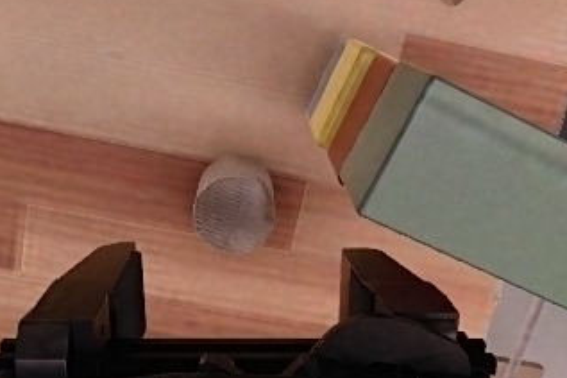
the cylinder range from camera: 0.234 meters
true width of the cylinder: 0.028 meters
